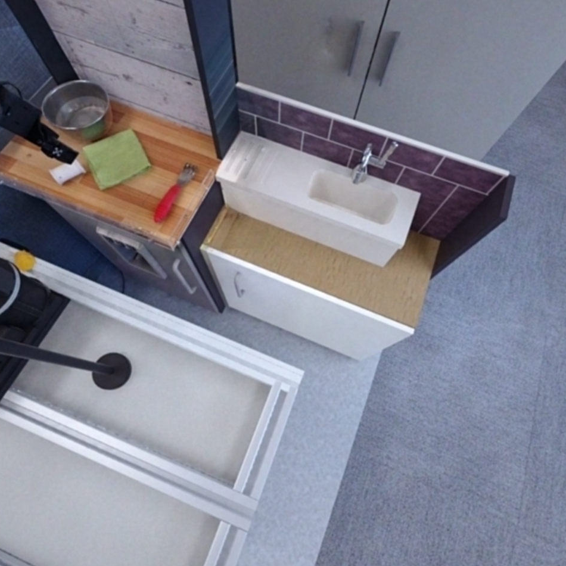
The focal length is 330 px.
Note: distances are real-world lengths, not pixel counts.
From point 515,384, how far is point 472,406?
0.165 m

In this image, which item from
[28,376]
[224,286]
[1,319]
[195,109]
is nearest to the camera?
[1,319]

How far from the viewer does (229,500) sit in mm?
453

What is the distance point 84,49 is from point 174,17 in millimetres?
243

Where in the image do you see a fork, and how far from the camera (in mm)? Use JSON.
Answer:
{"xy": [165, 204], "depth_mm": 596}

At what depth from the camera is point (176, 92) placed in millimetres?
603

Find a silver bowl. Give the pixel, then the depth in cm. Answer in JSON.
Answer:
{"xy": [90, 113], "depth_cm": 68.1}

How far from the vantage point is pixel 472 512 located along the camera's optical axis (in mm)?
941

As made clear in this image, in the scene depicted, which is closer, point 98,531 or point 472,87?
point 98,531

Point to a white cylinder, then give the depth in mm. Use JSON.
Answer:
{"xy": [60, 171], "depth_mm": 598}

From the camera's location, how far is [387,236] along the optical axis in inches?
23.81

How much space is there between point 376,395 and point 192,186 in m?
0.827

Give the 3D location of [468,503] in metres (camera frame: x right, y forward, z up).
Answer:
(0.535, 0.948, -0.637)

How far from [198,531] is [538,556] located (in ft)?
3.343

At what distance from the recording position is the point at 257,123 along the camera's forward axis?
64.5 cm

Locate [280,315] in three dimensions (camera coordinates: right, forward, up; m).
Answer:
(-0.006, 0.940, -0.093)

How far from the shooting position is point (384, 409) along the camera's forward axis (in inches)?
40.56

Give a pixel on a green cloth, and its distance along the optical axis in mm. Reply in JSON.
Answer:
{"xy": [121, 160], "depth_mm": 635}

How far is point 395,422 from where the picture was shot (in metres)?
1.019

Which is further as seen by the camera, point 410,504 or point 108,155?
point 410,504

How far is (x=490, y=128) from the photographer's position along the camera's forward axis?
40.47 inches
